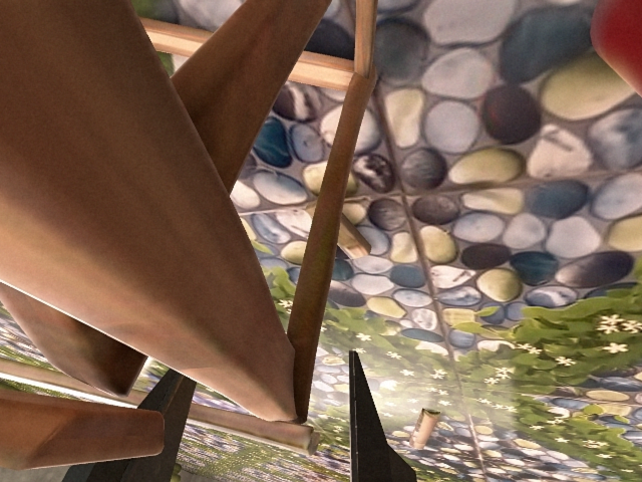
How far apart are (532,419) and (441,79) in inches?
23.73

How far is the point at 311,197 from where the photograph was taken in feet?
1.164

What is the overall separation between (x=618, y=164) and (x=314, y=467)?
5.247 feet

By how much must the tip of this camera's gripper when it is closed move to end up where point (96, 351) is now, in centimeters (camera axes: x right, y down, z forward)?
(-1.4, -1.9, -5.9)

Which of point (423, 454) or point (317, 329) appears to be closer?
point (317, 329)

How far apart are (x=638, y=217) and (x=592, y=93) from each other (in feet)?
0.387

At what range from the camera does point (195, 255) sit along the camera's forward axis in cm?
4.3

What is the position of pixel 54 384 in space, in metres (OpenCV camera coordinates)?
(-0.092, 0.049, 0.132)

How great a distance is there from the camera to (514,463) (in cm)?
78.9

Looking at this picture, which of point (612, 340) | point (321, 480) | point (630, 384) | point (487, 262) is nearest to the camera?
point (487, 262)

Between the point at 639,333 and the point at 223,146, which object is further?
the point at 639,333

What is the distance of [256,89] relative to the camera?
0.085 metres

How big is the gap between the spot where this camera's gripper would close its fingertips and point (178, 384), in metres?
0.025

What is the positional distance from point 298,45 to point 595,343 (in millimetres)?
463

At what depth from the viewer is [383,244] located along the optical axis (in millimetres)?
376

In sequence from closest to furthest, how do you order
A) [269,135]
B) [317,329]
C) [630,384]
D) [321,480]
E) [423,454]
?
[317,329] → [269,135] → [630,384] → [423,454] → [321,480]

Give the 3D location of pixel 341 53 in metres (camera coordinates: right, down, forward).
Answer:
(0.014, -0.126, 0.246)

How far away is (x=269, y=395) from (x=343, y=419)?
89.2 cm

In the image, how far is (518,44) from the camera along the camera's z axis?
21.1cm

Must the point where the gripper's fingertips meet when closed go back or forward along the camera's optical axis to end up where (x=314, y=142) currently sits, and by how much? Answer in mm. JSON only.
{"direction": "forward", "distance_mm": 201}

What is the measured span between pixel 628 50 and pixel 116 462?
0.238m

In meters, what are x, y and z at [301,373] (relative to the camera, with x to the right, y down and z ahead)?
(-0.007, 0.046, 0.130)

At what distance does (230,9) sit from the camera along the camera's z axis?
0.247 m

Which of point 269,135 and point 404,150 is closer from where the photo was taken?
point 404,150

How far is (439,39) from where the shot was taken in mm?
222

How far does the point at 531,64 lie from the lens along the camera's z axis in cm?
21.7

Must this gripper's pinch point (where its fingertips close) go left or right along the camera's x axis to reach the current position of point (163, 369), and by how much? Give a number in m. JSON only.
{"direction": "left", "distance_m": 0.391}
